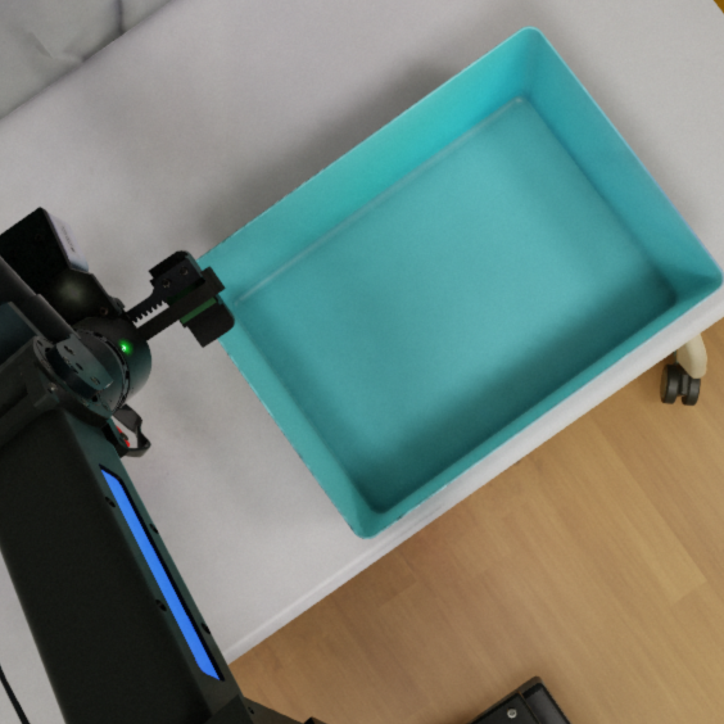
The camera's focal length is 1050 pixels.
### Estimate depth: the spot at pixel 519,267. Report lengths in cm. Digits only.
88.4

### Give the 3D distance separating the spot at pixel 401,91 and the turquoise storage box at 476,329. Report lengths in cm. Digits only.
21.7

### What's the depth of the turquoise storage box at 476,329 in this frame? Report lengths in cm. Digits only.
88.2

